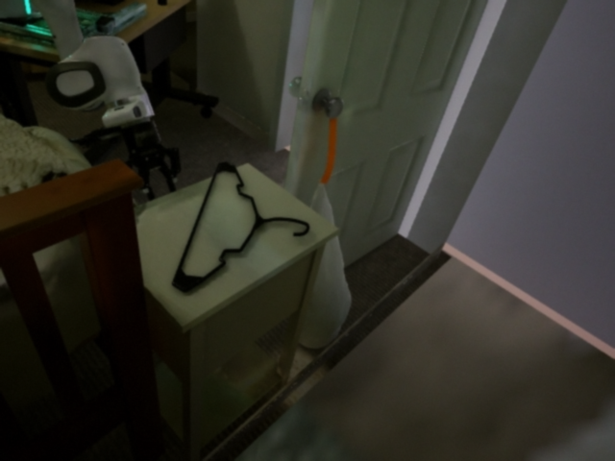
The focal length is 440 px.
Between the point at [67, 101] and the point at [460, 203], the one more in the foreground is the point at [67, 101].
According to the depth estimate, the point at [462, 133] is 1.7 meters from the camera.
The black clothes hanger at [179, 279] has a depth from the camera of 0.8 meters.
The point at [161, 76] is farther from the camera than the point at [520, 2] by 1.0 meters.
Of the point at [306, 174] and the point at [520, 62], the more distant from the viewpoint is the point at [520, 62].
